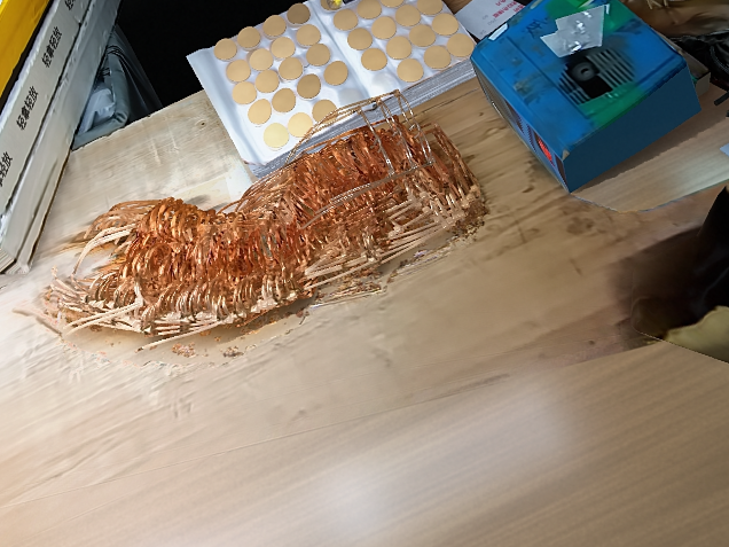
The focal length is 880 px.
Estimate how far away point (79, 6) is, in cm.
144.0
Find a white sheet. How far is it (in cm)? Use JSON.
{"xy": [235, 114], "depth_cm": 130.4}
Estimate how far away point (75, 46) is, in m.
1.436
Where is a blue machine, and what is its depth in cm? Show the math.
Pixel: (567, 102)
Endpoints: (533, 0), (647, 146)
Apparent size = √((647 − 533)² + (146 − 0)²) = 185 px
Physical size ≈ 25.5 cm
Depth = focal length × physical size ÷ apparent size = 880 × 25.5 ÷ 185 = 121.3 cm
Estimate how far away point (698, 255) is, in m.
1.062
